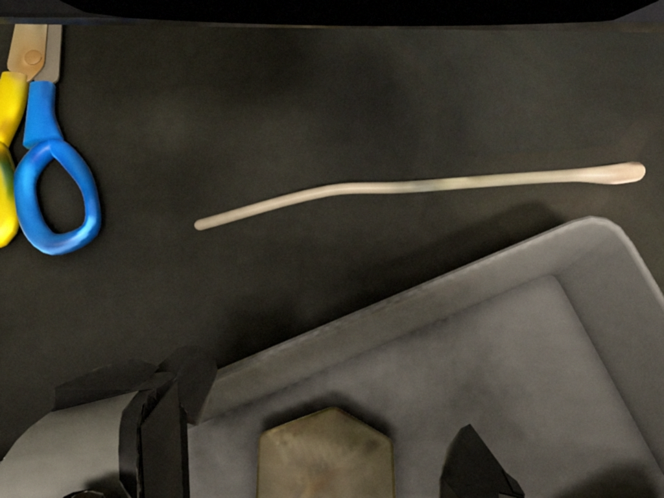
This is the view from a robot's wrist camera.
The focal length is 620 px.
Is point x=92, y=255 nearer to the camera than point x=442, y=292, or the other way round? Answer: point x=442, y=292
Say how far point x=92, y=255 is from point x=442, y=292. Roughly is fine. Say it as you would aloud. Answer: twelve centimetres
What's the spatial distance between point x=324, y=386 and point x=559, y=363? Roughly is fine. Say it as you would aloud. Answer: seven centimetres
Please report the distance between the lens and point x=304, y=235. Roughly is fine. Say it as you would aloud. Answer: twenty-one centimetres
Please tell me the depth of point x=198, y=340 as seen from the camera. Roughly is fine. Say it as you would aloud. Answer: twenty centimetres
